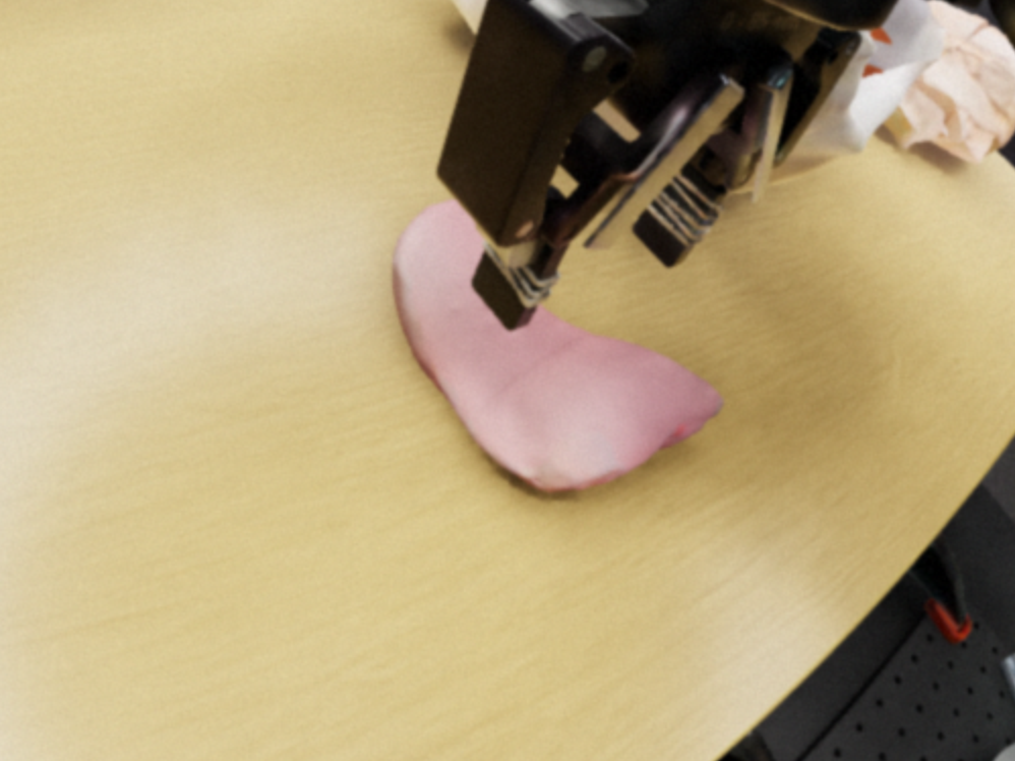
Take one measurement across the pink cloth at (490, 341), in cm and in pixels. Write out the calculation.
Real size ≈ 12.2 cm
Endpoints: (392, 271), (650, 457)
Size in the image = √((650 - 392)² + (457 - 271)²) = 318 px
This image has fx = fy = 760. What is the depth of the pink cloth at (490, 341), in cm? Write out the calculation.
Depth = focal length · real size / size in the image = 760 · 12.2 / 318 = 29.2 cm
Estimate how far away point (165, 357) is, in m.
0.26
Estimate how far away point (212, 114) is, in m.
0.35
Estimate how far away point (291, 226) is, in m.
0.32
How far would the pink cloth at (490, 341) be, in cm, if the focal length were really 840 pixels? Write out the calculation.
Depth = focal length · real size / size in the image = 840 · 12.2 / 318 = 32.2 cm
